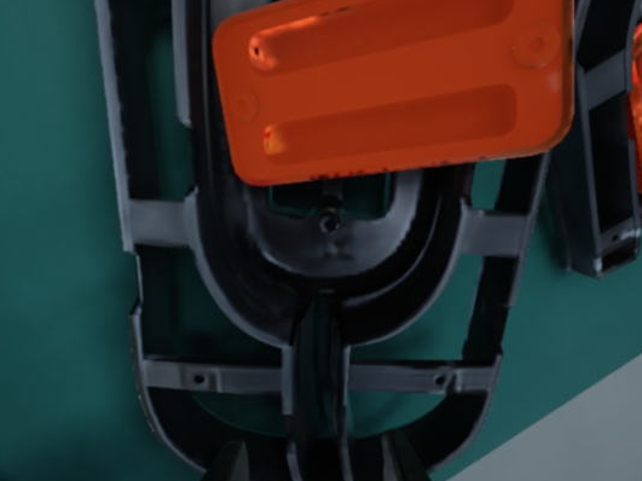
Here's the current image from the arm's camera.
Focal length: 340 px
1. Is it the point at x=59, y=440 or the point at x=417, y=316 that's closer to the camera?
The point at x=417, y=316
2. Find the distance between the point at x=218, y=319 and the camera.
About 0.114 m
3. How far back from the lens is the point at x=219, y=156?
About 0.087 m
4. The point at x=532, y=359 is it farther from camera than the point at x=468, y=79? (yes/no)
Yes
